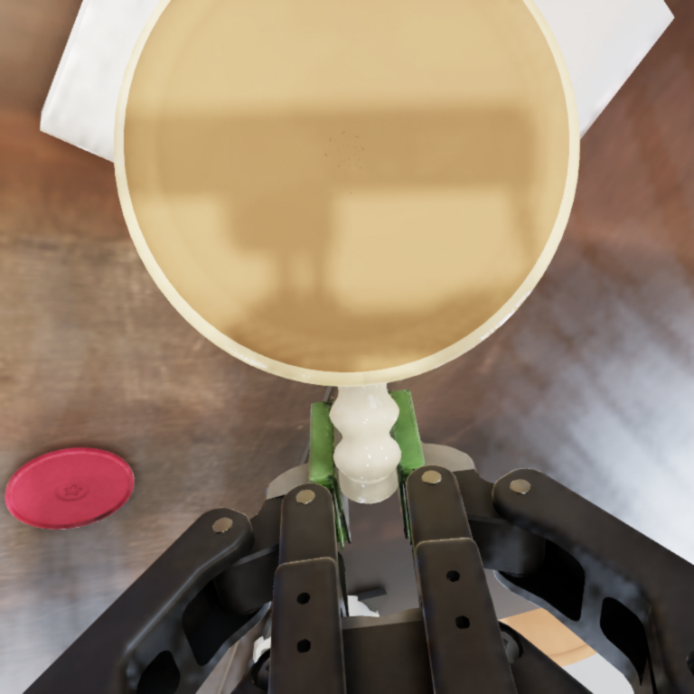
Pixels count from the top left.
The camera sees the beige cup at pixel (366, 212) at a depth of 4.1 inches.
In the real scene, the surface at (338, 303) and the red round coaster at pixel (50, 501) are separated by 16.5 inches, point to point.
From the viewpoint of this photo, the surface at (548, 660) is 3.5 inches away.
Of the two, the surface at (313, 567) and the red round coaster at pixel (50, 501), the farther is the red round coaster at pixel (50, 501).
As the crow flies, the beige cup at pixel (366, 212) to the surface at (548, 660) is 3.3 inches.
